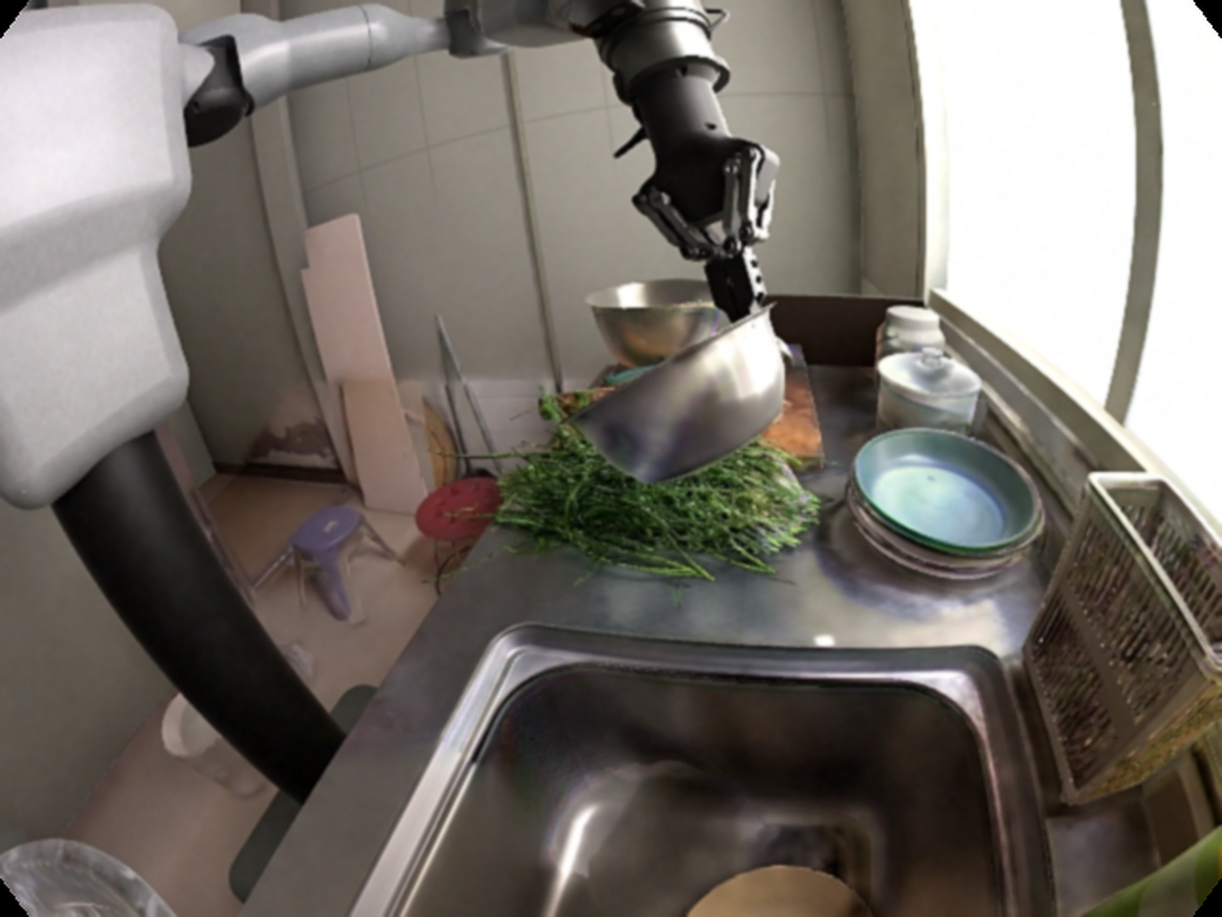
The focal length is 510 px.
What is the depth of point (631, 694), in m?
0.378
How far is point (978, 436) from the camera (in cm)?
54.5
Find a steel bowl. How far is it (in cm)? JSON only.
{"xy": [728, 413], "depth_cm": 28.3}
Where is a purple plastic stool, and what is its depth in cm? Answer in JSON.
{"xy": [331, 543], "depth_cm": 143.3}
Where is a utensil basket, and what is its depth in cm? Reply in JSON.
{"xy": [1138, 574], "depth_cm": 16.3}
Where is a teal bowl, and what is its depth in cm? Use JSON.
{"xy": [913, 470], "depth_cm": 48.3}
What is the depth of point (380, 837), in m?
0.241
